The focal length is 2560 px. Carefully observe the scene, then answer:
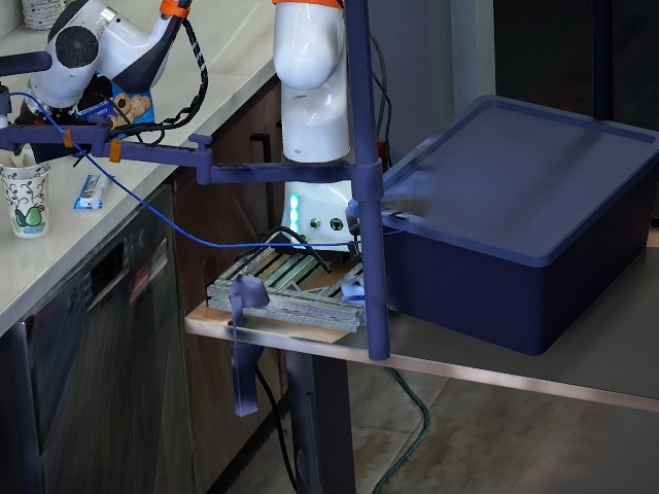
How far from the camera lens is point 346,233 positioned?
4.278 meters

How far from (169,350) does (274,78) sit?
0.711 m

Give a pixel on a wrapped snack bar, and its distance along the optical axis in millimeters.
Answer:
(97, 190), 4459 millimeters

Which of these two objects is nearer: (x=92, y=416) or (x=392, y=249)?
(x=392, y=249)

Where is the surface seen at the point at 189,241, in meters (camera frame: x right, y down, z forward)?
(-0.264, -0.011, 4.844)

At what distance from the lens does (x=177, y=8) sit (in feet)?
13.304

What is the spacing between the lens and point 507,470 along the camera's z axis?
5265mm

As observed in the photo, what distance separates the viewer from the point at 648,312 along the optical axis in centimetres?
409.7

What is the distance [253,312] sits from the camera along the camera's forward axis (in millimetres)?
4177

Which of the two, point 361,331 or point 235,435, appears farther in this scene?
point 235,435

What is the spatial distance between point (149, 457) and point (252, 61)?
0.856 m

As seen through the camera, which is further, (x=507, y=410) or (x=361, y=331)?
(x=507, y=410)

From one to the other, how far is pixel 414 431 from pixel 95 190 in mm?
1240

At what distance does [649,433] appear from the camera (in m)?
5.375

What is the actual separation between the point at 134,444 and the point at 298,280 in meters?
0.576

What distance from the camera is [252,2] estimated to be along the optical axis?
5.388 meters

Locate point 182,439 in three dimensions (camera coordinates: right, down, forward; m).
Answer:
(-0.277, 0.365, 4.840)

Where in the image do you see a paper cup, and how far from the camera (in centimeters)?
(33, 216), 432.1 centimeters

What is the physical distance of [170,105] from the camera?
487.0 centimetres
